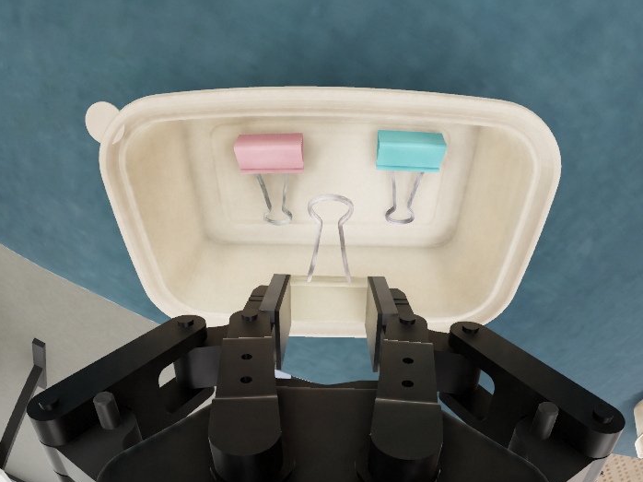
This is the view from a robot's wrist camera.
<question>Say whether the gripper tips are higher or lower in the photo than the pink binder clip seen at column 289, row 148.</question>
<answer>lower</answer>
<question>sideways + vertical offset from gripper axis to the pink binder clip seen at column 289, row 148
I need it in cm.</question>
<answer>1.8 to the left and 5.8 up</answer>
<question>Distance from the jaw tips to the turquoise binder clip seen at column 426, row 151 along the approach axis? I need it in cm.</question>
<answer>3.9</answer>
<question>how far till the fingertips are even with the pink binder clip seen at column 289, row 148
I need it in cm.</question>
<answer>3.9</answer>
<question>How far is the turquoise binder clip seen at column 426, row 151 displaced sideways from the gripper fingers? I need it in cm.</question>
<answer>4.5 to the right</answer>
